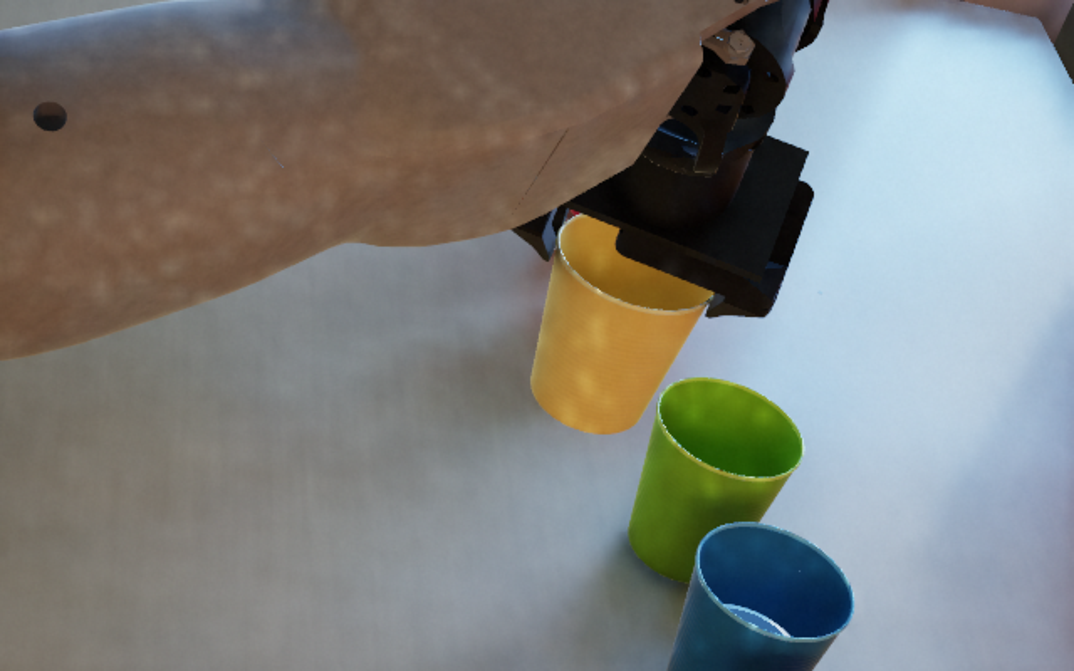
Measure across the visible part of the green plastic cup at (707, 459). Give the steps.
Real span ≈ 10.1 cm
Edge pixels: (639, 557), (756, 391)
Span in the image = √((756 − 639)² + (557 − 391)²) = 203 px
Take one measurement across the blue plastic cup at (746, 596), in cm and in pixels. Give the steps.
Real span ≈ 7.7 cm
Edge pixels: (686, 596), (854, 596)
Span in the image = 854 − 686 = 168 px
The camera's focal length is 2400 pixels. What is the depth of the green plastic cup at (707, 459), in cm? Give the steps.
Distance = focal length × real span ÷ span in the image = 2400 × 10.1 ÷ 203 = 119.4 cm
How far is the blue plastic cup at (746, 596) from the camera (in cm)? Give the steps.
Distance = focal length × real span ÷ span in the image = 2400 × 7.7 ÷ 168 = 110.0 cm
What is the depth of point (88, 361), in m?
1.191
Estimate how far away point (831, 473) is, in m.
1.299
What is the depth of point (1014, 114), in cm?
171.3
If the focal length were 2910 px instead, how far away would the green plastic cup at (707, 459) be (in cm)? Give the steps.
Distance = focal length × real span ÷ span in the image = 2910 × 10.1 ÷ 203 = 144.8 cm
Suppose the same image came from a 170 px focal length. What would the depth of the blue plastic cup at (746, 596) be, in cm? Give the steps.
Distance = focal length × real span ÷ span in the image = 170 × 7.7 ÷ 168 = 7.8 cm
